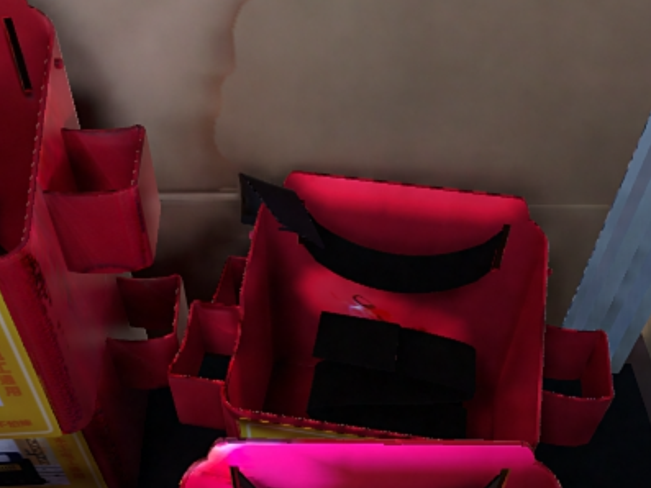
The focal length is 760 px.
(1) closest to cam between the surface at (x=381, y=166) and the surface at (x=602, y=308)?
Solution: The nearer one is the surface at (x=381, y=166).
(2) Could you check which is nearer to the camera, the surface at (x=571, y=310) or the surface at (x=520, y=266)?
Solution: The surface at (x=520, y=266) is nearer.
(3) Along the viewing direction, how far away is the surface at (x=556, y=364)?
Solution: I'd say 410 millimetres.
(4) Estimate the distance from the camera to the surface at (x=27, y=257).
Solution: The depth is 271 millimetres.
